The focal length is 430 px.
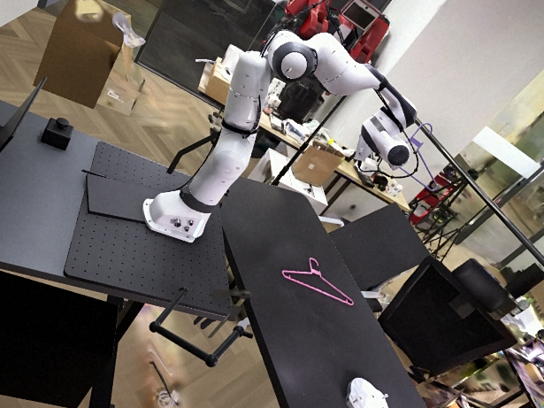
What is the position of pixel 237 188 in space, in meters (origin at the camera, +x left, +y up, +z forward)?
(0.167, 0.077, 2.084)

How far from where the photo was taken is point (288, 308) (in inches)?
64.97

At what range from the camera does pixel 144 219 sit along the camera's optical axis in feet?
4.555

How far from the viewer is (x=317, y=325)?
5.496ft

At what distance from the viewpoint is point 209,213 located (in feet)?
4.722

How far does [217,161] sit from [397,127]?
0.569m

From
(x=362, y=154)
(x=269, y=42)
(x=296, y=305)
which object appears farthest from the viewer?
(x=296, y=305)

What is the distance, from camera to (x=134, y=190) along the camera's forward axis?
146.4 centimetres

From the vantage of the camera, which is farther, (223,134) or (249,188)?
(249,188)

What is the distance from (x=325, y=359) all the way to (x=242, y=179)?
98.5 centimetres

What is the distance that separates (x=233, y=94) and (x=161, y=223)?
483mm

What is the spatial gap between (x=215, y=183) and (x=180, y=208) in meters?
0.149

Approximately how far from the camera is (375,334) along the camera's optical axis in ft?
6.108

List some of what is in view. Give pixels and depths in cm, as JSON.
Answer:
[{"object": "tall thin pole", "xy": [505, 219], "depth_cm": 141.2}, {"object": "purple coat hanger", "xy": [419, 143], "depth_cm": 166.9}, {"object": "emergency stop box", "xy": [55, 134], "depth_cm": 140.6}]

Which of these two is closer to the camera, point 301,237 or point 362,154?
point 362,154

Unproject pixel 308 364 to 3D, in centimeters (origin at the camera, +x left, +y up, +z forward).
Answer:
(-12.5, -55.3, 149.3)

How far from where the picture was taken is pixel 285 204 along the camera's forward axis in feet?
7.379

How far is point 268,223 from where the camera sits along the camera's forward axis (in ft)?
6.603
